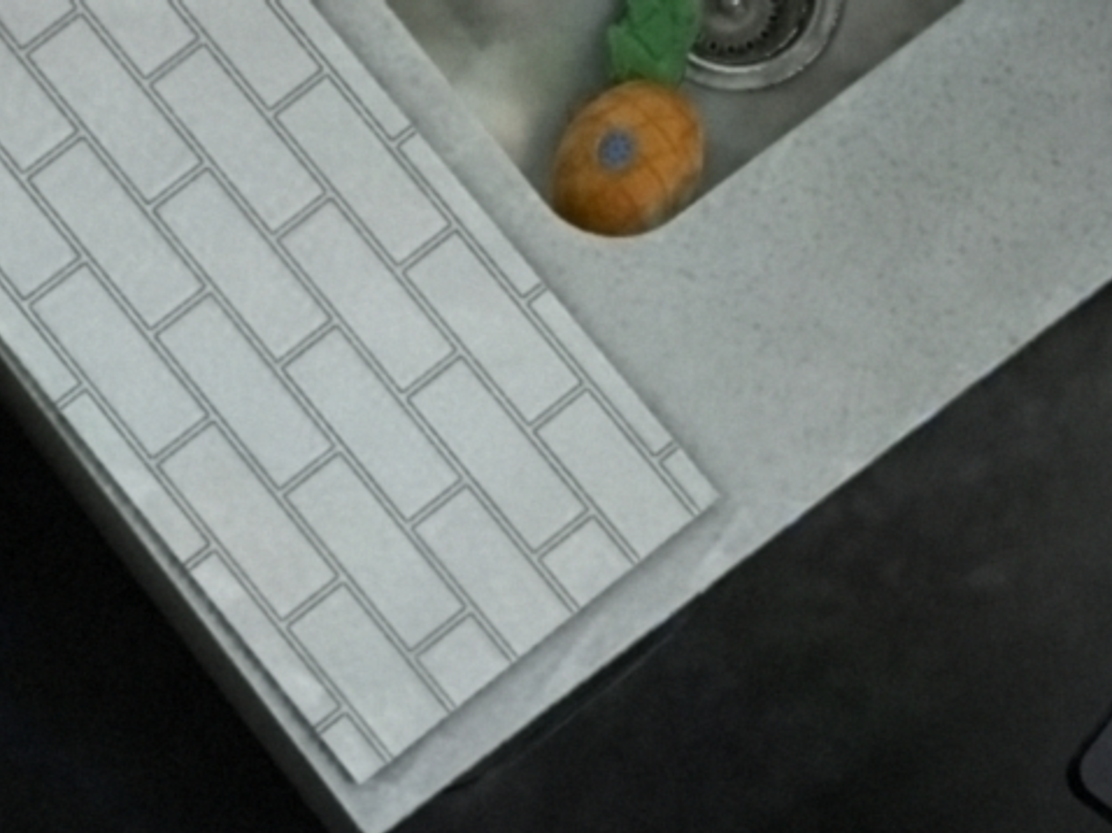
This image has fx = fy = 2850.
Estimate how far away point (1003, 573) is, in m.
2.237
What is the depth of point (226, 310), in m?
1.360
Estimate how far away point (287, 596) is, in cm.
134.2
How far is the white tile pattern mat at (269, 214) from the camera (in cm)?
137.2
